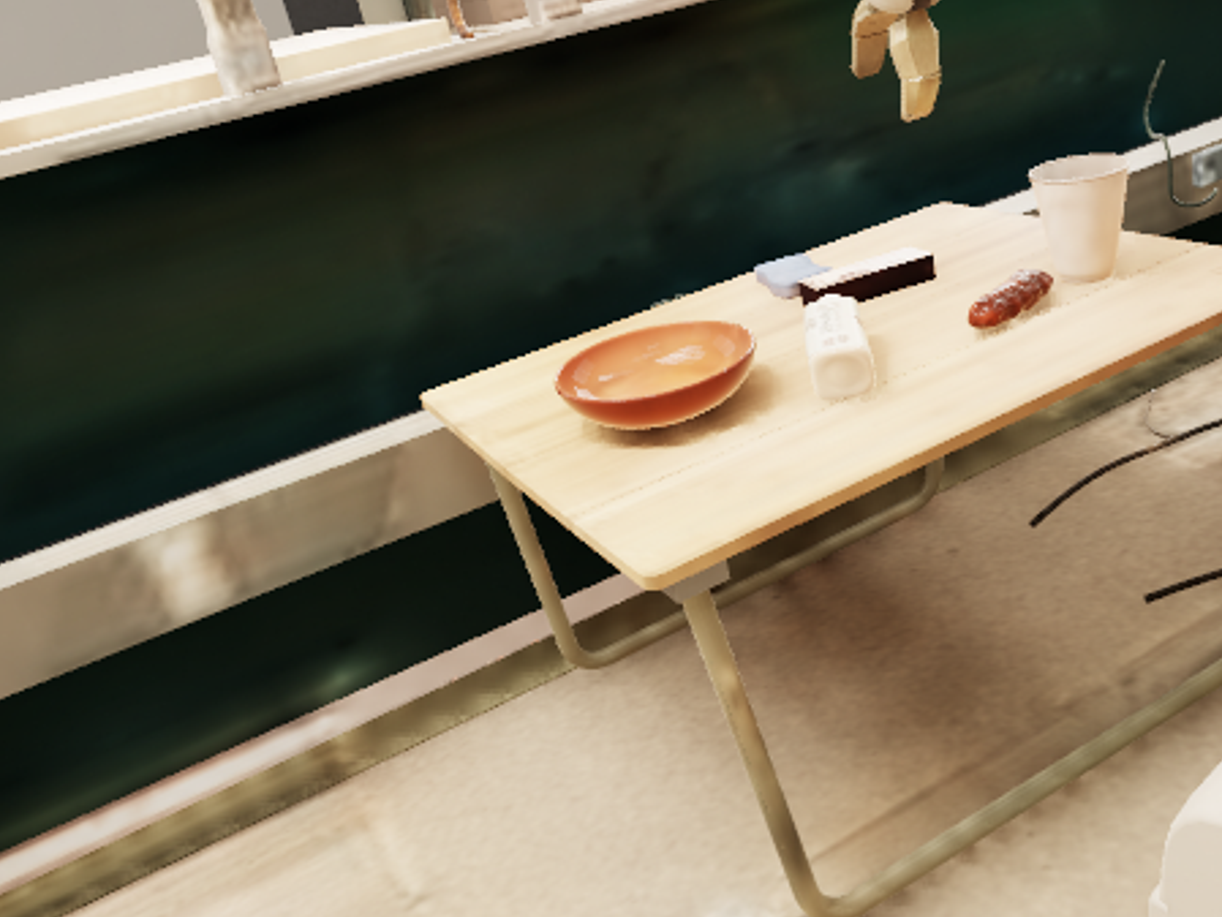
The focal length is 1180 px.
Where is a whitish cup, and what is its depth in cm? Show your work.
Location: (1079, 246)
Edge pixels: (1079, 155), (1079, 285)
Apparent span = 285 − 155 = 130 px
Physical span ≈ 14.8 cm
Depth = focal length × physical span / apparent span = 1180 × 14.8 / 130 = 134.3 cm
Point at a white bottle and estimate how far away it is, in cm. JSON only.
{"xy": [842, 344], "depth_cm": 111.8}
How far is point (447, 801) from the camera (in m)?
1.414
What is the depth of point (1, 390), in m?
1.297
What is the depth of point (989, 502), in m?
1.816
